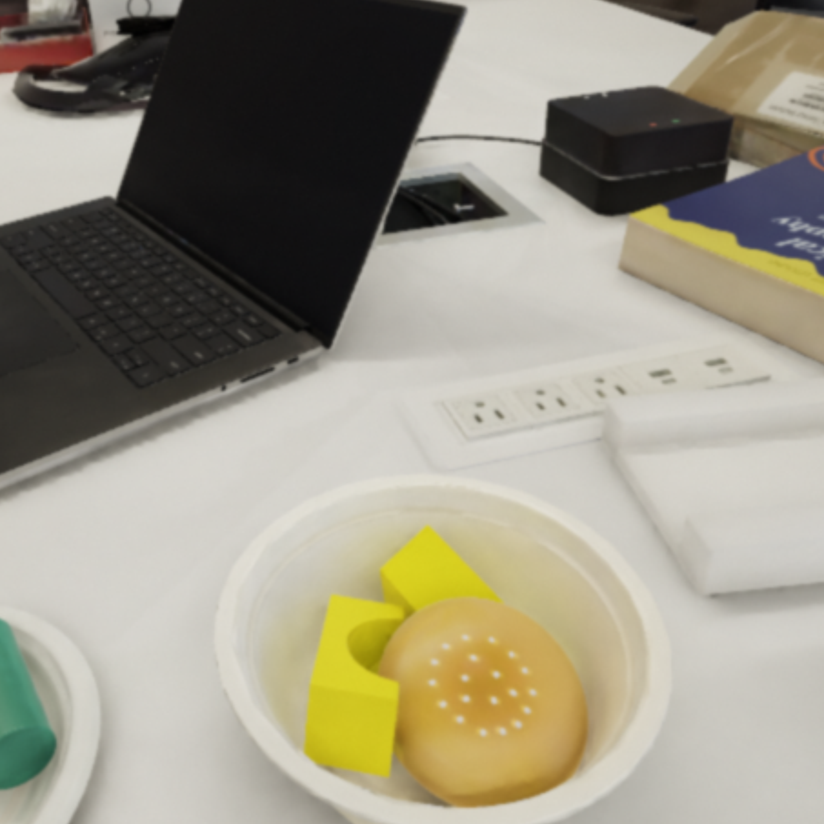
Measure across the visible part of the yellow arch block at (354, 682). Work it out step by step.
Real size ≈ 6.4 cm
Edges: (345, 769), (364, 600)
Apparent size = sqrt((364 - 345)^2 + (769 - 600)^2) = 170 px
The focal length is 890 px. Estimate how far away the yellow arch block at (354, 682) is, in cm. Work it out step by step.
Depth = focal length * real size / apparent size = 890 * 6.4 / 170 = 33.5 cm
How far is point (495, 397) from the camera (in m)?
0.52
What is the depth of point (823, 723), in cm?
33.2
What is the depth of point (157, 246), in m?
0.72
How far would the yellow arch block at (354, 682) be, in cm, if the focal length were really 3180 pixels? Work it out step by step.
Depth = focal length * real size / apparent size = 3180 * 6.4 / 170 = 119.7 cm
